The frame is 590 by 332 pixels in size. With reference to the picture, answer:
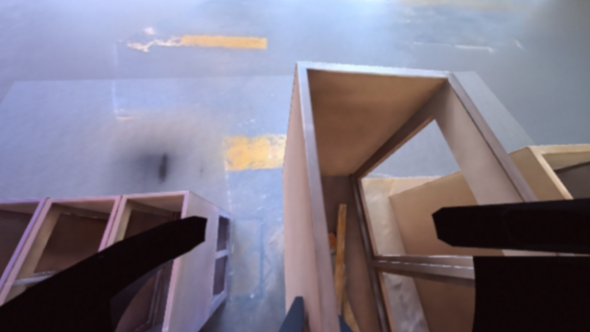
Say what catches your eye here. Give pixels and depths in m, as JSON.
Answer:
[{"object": "brown wooden box", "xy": [325, 168], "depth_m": 0.270}]

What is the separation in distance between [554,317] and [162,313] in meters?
0.622

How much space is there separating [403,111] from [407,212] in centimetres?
19.3

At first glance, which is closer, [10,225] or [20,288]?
[20,288]

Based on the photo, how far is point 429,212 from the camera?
9.81 inches

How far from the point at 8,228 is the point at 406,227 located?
758 millimetres

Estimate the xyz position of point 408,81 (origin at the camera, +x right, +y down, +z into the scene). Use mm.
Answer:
(86, -64, 134)

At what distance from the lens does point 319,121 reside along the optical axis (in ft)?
0.559

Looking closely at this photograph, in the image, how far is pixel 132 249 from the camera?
0.047ft

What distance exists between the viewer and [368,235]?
0.815 ft

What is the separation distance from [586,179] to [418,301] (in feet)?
0.786

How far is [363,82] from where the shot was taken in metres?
0.133

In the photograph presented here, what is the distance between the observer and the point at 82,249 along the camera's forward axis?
0.386 m

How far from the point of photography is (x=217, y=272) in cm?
63.0

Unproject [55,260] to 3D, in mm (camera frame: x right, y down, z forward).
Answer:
(-455, 178, 335)

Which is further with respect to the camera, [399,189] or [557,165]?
[399,189]

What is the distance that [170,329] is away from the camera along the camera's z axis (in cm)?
27.7

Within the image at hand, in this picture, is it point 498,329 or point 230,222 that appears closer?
point 498,329
